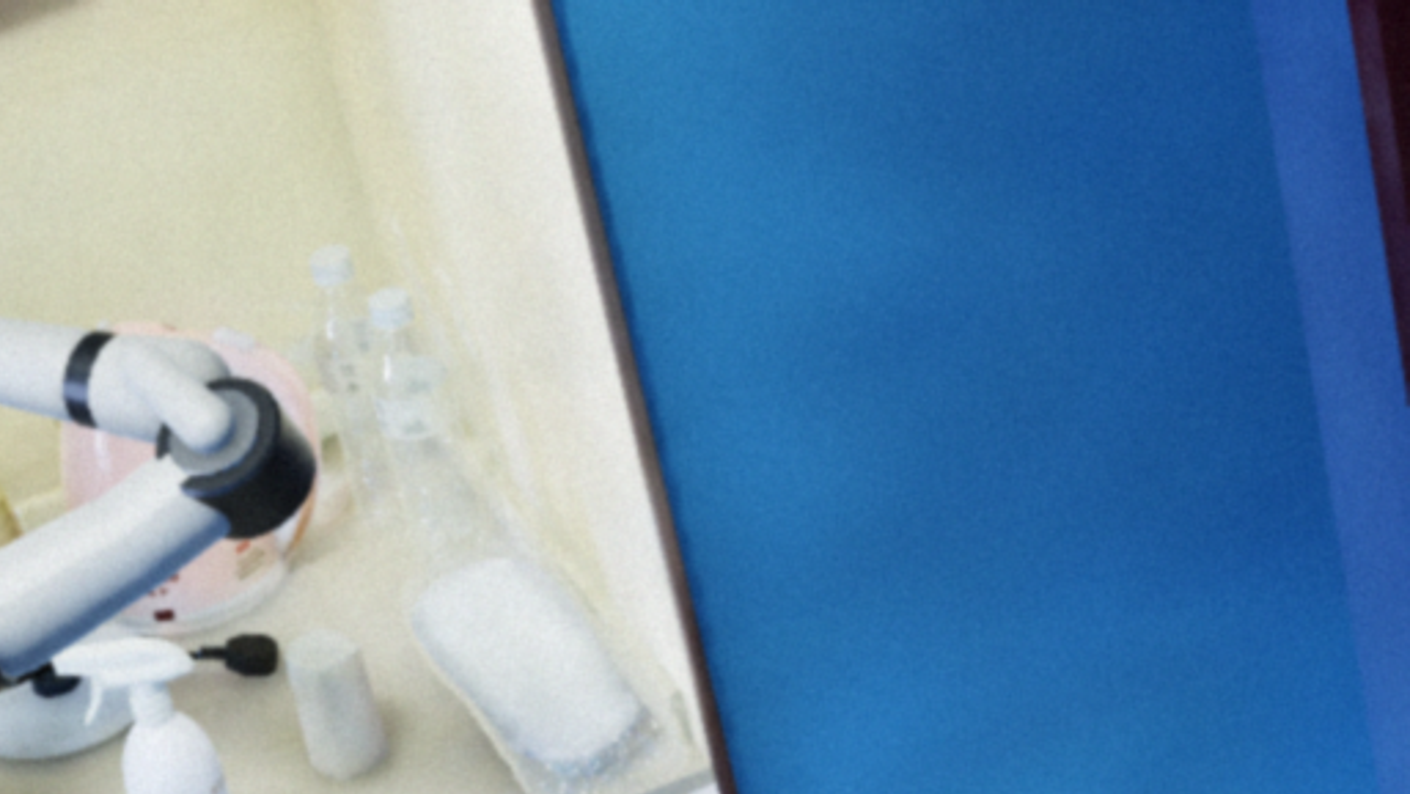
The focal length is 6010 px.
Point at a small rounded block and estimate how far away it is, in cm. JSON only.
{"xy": [339, 745], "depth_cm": 435.0}
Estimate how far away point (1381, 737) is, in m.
4.442
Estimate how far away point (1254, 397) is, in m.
4.278
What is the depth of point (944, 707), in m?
4.317
